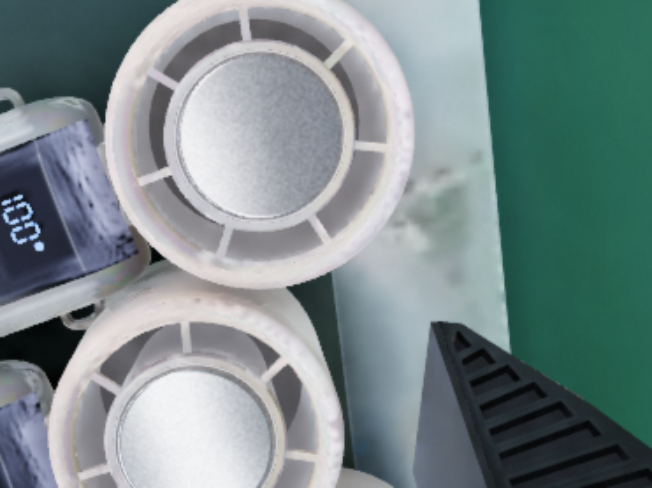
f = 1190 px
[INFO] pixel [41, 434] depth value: 231 millimetres
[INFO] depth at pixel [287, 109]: 208 millimetres
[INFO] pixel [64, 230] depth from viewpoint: 222 millimetres
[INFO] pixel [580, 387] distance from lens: 291 millimetres
